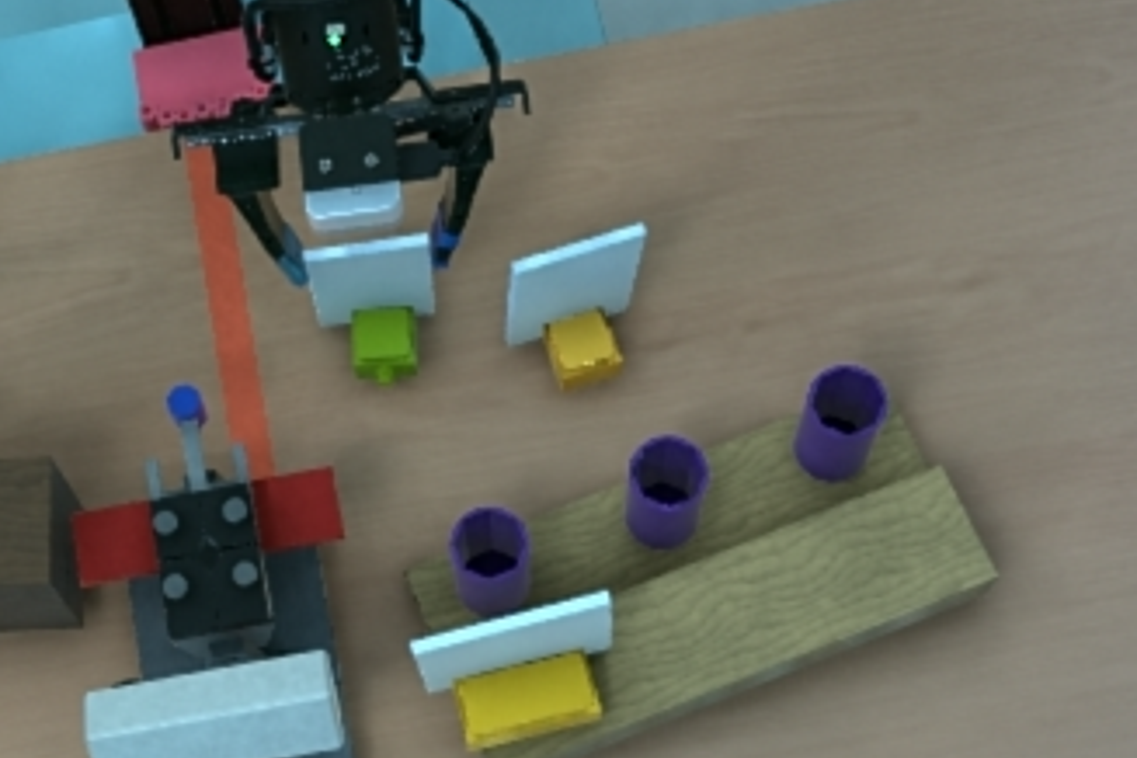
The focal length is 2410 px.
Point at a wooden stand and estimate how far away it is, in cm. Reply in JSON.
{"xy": [804, 575], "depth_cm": 114.4}
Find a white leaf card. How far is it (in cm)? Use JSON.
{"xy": [349, 279], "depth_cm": 118.8}
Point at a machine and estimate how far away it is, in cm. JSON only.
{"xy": [189, 724], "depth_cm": 98.7}
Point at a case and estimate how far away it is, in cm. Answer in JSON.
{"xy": [15, 512], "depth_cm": 113.9}
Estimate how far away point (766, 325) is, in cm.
122.2
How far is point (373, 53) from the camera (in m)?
1.083
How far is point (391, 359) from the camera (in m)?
1.218
